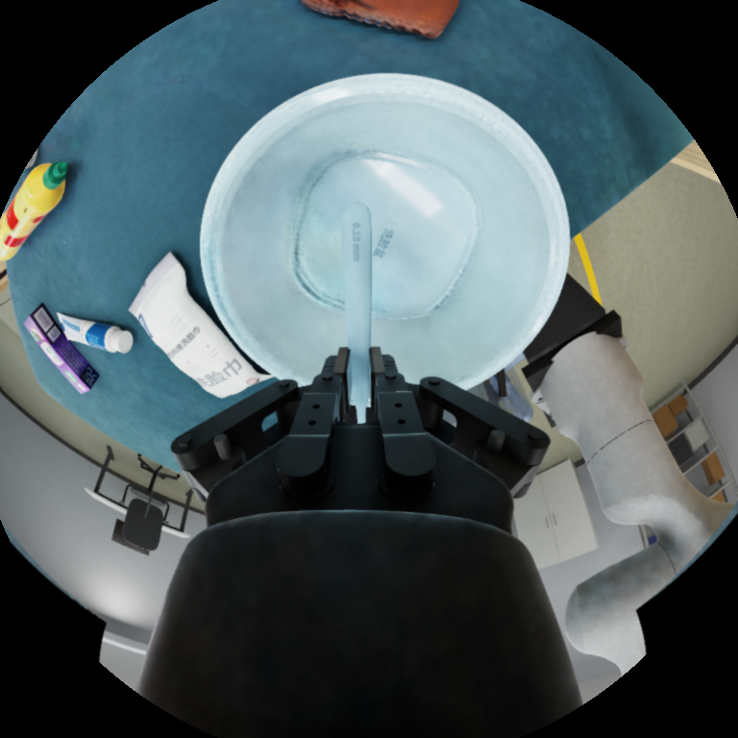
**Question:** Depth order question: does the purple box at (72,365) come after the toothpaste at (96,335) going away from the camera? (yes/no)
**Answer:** Yes.

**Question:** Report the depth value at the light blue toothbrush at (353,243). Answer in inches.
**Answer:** About 5.0 in.

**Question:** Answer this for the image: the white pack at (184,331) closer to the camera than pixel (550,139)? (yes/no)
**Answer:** No.

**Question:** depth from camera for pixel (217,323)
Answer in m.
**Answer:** About 0.285 m.

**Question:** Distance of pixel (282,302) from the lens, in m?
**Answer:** About 0.236 m.

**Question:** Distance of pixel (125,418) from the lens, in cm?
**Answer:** About 44.5 cm.

